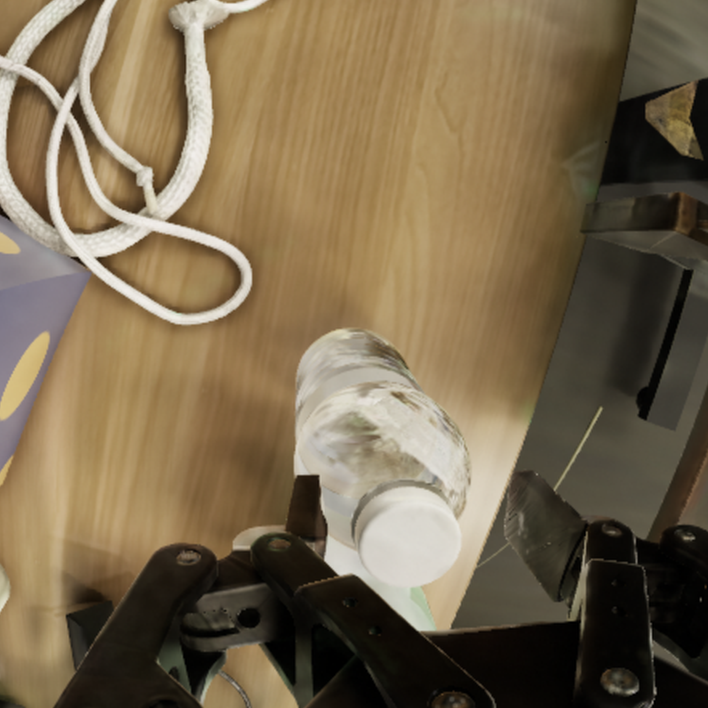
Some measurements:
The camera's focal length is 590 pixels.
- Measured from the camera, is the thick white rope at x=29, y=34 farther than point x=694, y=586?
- Yes.
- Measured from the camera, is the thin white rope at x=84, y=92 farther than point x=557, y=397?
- No.
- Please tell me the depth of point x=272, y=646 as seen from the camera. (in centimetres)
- I'd estimate 11.5 cm.
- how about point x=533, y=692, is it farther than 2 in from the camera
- Yes.
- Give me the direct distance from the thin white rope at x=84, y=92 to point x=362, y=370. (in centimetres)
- I get 22.2 cm.
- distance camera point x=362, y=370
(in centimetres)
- About 25.5 cm from the camera.
